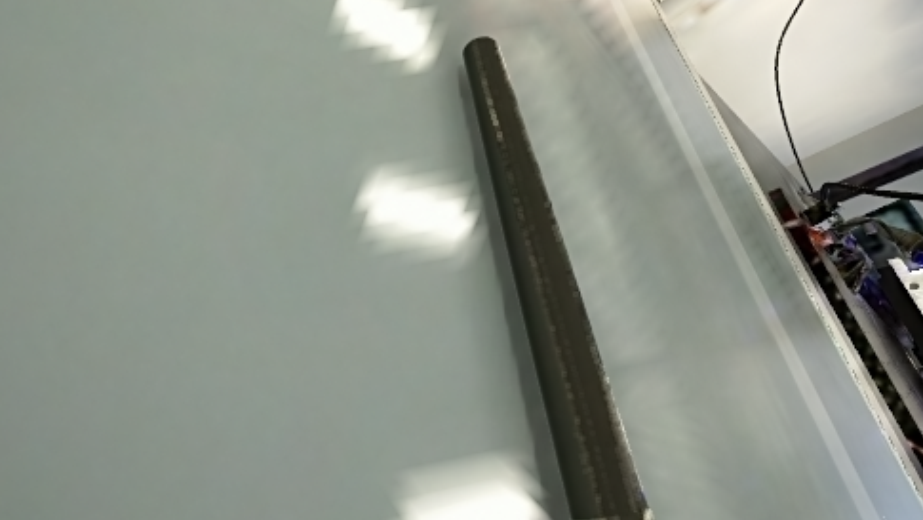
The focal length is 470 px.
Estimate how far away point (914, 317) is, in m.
0.453
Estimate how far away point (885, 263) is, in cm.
76.1
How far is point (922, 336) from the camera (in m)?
0.447
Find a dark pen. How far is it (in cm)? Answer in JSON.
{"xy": [581, 467], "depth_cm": 5.8}
